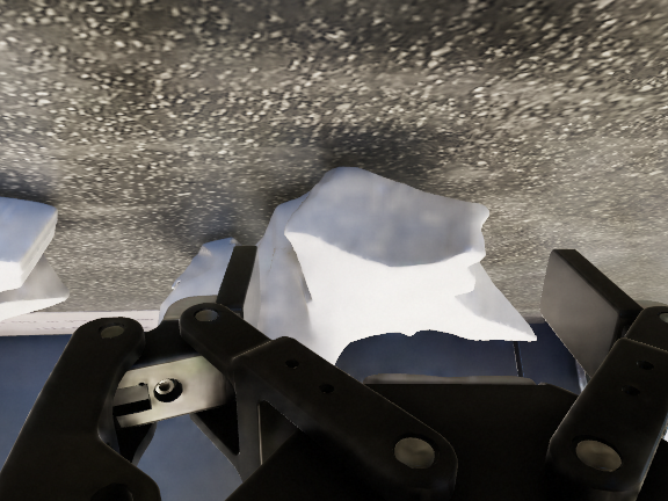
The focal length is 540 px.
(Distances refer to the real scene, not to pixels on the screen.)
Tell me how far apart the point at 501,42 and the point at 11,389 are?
0.653 meters

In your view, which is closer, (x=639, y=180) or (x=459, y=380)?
(x=459, y=380)

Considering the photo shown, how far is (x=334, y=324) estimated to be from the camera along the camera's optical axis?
192 millimetres

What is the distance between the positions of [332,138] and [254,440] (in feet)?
0.456

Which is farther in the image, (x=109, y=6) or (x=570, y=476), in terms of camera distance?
(x=109, y=6)

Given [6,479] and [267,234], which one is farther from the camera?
[267,234]

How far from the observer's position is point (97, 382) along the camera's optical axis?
0.093m

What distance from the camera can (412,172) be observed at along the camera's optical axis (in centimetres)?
25.0

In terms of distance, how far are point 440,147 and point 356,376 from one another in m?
0.520

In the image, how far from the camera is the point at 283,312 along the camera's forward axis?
8.05 inches

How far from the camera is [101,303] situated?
48.1cm

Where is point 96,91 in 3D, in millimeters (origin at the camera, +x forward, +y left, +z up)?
(171, 76, 51)

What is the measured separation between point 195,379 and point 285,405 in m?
0.034

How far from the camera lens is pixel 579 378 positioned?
776 mm

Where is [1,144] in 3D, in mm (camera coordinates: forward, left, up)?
(198, 125, 40)

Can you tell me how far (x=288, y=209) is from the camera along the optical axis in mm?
253

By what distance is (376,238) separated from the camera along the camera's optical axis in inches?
7.37
